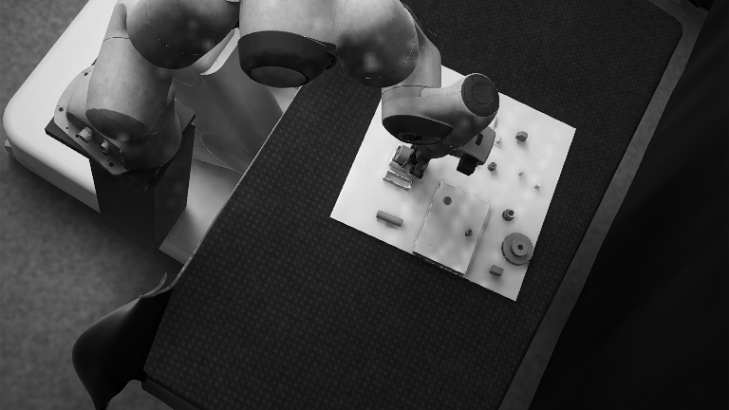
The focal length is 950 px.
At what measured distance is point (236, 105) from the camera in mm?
1897

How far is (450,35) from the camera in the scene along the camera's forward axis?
1910 mm

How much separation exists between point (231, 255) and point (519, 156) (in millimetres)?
597

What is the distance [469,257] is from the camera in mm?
1770

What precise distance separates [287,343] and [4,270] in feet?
3.39

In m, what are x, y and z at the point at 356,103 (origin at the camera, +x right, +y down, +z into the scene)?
(-0.016, -0.195, 1.827)

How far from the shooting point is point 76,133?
167.1 cm

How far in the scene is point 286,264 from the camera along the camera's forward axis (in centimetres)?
171.5

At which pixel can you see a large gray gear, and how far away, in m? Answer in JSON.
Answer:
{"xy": [514, 243], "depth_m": 1.789}

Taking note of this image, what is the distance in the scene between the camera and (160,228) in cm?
207.5

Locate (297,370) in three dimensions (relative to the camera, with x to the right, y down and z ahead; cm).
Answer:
(-11.8, 29.1, 166.9)

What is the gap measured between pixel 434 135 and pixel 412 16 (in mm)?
195

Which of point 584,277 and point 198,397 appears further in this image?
point 584,277

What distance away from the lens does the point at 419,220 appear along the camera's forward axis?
70.20 inches

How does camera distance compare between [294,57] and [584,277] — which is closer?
[294,57]

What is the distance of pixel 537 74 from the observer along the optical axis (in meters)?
1.93

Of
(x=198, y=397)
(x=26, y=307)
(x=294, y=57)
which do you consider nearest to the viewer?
(x=294, y=57)

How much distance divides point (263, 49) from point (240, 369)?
0.72 metres
